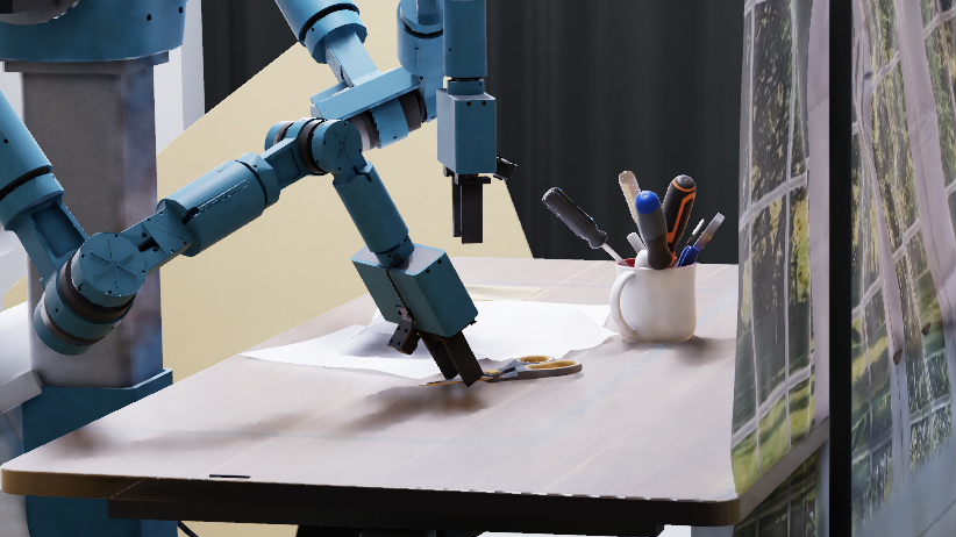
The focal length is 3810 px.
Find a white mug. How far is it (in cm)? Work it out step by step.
Pixel: (655, 306)
Endpoints: (653, 269), (653, 344)
Size in pixels = 344 - 269 = 75 px
Physical size ≈ 8.8 cm
Distance from the camera = focal length * physical size / size in pixels = 3810 * 8.8 / 75 = 447.0 cm
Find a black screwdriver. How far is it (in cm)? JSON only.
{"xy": [571, 216], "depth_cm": 439.9}
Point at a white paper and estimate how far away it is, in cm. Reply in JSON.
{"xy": [544, 338], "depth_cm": 439.1}
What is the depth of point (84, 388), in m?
4.353
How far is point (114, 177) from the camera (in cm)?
431.0
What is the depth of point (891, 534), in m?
4.308
